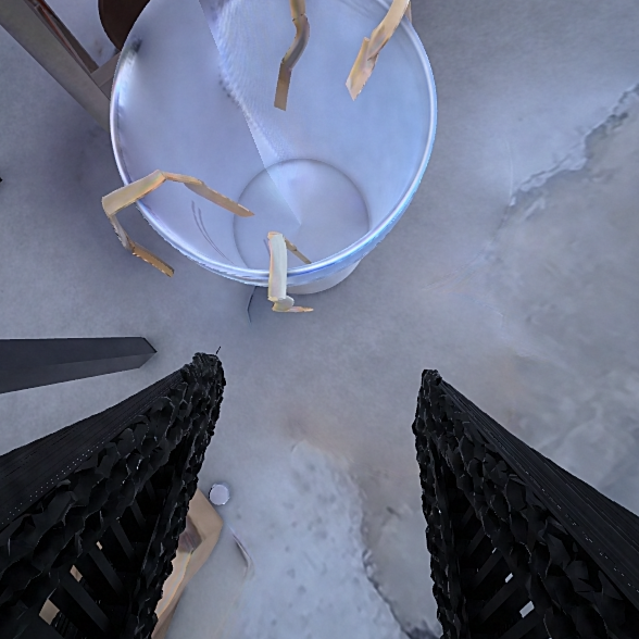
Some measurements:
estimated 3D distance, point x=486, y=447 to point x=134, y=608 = 7 cm
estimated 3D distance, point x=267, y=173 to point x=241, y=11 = 30 cm
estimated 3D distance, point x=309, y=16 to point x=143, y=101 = 20 cm
